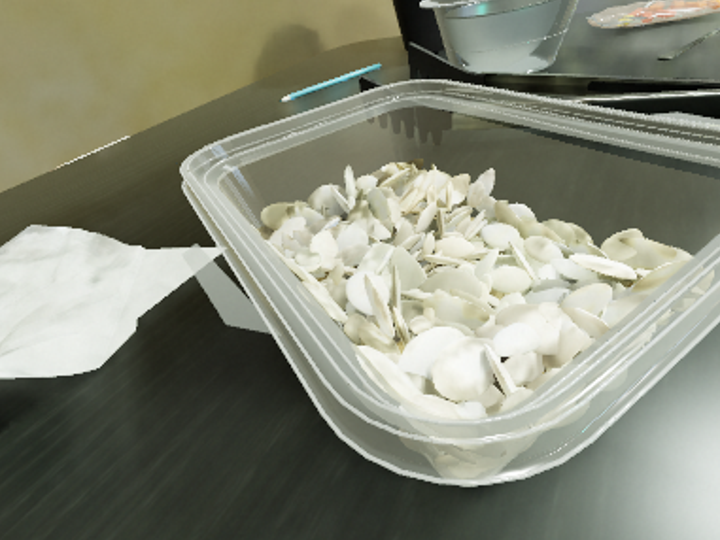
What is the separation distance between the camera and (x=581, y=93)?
30.9cm

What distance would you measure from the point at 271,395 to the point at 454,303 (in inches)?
3.27

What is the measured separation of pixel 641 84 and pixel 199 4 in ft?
2.094

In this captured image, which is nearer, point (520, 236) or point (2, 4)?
point (520, 236)

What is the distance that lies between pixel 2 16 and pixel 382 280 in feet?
1.925

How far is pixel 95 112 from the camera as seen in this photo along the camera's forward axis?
545mm

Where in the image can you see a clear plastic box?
(397, 118)

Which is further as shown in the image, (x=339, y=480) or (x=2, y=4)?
(x=2, y=4)

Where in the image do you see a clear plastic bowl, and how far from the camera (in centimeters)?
(539, 10), 36.7 centimeters

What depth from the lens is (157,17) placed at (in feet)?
1.941

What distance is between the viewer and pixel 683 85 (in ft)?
0.870

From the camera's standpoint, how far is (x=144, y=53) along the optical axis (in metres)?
0.584

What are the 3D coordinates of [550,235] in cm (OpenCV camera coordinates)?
(7.5, -1.1, 13.9)

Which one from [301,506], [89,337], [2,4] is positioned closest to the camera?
[301,506]

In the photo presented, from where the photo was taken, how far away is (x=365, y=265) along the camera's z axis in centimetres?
14.5

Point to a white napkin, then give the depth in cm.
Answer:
[40, 289], 23.7 cm

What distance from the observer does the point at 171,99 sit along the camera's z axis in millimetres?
622

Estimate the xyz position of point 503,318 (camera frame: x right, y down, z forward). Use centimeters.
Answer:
(4.4, 1.6, 10.6)

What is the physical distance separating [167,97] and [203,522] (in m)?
0.652

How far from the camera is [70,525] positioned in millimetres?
120
